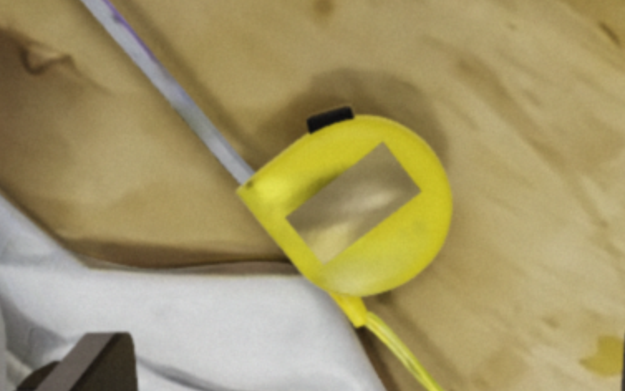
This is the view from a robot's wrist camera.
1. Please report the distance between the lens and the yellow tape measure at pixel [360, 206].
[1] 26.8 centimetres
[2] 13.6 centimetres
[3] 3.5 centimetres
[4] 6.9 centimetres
1
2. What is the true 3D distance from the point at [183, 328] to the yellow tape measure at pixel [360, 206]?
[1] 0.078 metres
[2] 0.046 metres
1
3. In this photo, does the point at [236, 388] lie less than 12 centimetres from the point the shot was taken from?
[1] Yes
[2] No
2
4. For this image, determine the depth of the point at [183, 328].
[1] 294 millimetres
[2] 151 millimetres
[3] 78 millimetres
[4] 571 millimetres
1
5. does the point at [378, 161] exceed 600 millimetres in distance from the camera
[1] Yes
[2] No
2
